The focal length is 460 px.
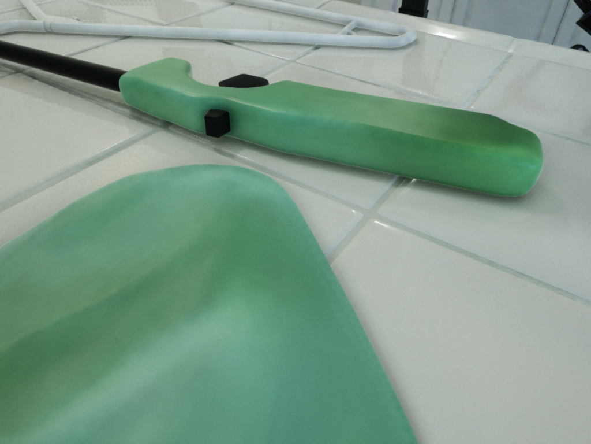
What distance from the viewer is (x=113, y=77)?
0.742 ft

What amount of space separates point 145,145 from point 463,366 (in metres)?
0.155

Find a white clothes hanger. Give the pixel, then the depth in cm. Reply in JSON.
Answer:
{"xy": [165, 31], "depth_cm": 30.9}

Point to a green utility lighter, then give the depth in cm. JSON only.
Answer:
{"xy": [475, 143], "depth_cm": 17.7}

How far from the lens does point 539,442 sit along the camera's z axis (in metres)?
0.107

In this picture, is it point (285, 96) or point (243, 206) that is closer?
point (243, 206)

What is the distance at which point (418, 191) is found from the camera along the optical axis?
0.184 m

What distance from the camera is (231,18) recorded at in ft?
1.158

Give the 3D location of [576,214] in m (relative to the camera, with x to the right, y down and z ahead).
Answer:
(0.107, -0.003, 0.176)

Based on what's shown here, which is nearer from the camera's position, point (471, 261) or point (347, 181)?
point (471, 261)

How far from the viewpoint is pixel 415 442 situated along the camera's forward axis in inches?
4.01

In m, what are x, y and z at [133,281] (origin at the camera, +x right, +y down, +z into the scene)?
(-0.045, 0.016, 0.127)

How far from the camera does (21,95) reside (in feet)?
0.778

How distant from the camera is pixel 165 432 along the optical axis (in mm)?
94

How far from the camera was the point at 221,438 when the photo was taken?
0.093m

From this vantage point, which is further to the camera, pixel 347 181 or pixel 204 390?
pixel 347 181

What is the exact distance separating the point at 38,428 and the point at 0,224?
0.299 ft

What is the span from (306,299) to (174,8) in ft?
1.066

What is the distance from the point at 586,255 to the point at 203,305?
130 mm
